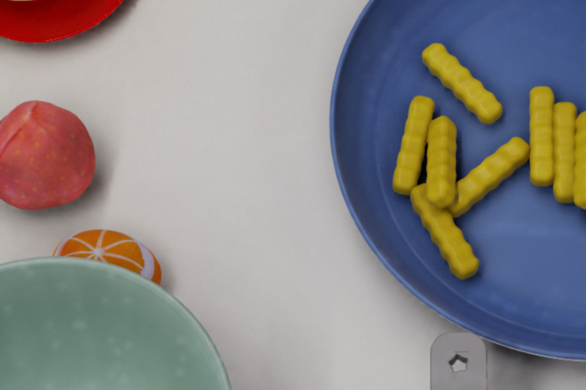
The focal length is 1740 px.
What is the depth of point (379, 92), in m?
0.861
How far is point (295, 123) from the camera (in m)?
0.870
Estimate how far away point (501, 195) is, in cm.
83.7
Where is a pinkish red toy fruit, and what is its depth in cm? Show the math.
Location: (41, 174)
Edges: (47, 102), (47, 208)
Apparent span = 208 - 102 = 106 px
Real span ≈ 5.1 cm
Depth = focal length · real span / apparent span = 1740 · 5.1 / 106 = 83.7 cm
